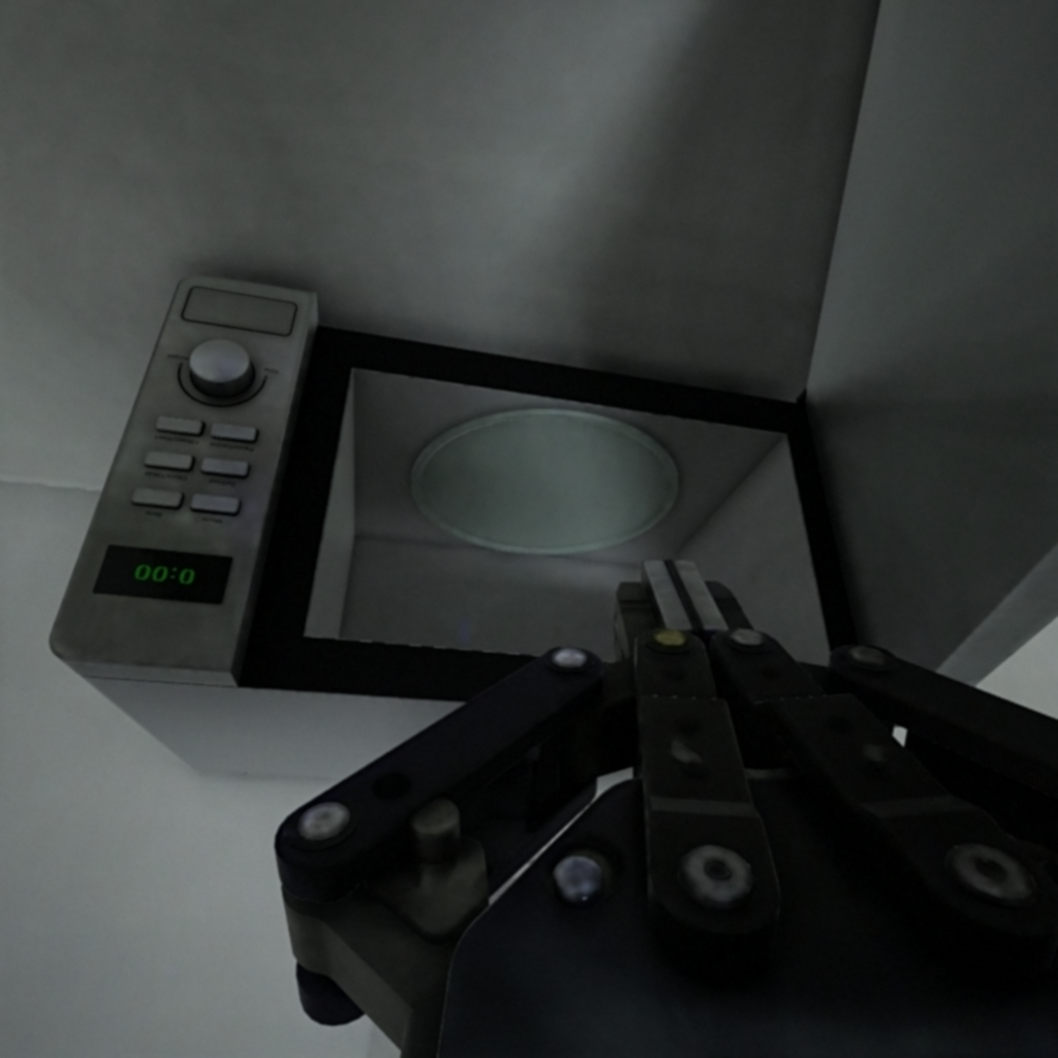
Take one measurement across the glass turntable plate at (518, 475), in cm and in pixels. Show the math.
Physical size ≈ 20.6 cm
Opposite edges: (411, 481), (677, 481)
Apparent size = 677 − 411 = 266 px
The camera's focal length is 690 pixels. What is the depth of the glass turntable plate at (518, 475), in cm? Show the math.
Distance from the camera = focal length × physical size ÷ apparent size = 690 × 20.6 ÷ 266 = 53.4 cm
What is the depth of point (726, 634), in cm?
12.3
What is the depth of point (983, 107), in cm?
21.1
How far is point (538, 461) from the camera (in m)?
0.52
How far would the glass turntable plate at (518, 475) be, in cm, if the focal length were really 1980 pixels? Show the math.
Distance from the camera = focal length × physical size ÷ apparent size = 1980 × 20.6 ÷ 266 = 153.3 cm
